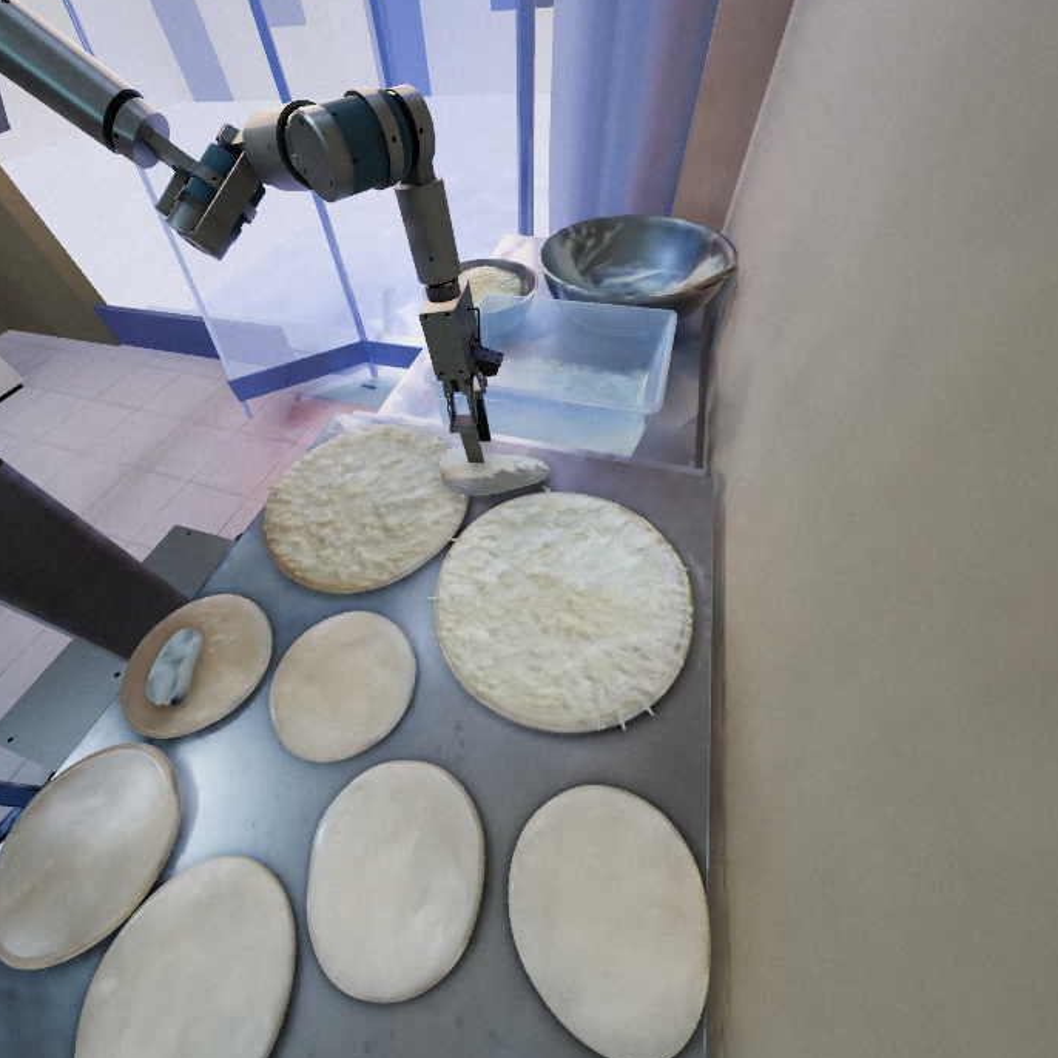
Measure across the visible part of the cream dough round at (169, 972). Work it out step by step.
Actual size ≈ 15.4 cm
Edges: (96, 972), (294, 972)
Size in the image = 294 - 96 = 198 px
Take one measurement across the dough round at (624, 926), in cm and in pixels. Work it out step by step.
Actual size ≈ 14.5 cm
Edges: (512, 926), (709, 926)
Size in the image = 709 - 512 = 197 px
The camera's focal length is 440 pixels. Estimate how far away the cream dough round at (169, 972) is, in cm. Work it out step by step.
Distance = focal length × actual size / size in the image = 440 × 15.4 / 198 = 34.2 cm
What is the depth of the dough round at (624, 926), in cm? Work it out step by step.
Distance = focal length × actual size / size in the image = 440 × 14.5 / 197 = 32.4 cm
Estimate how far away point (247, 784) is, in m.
0.42
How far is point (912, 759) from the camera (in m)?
0.20
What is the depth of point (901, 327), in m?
0.28
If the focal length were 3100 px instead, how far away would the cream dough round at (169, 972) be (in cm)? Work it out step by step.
Distance = focal length × actual size / size in the image = 3100 × 15.4 / 198 = 241.1 cm
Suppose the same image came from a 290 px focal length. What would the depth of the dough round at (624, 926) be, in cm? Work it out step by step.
Distance = focal length × actual size / size in the image = 290 × 14.5 / 197 = 21.3 cm
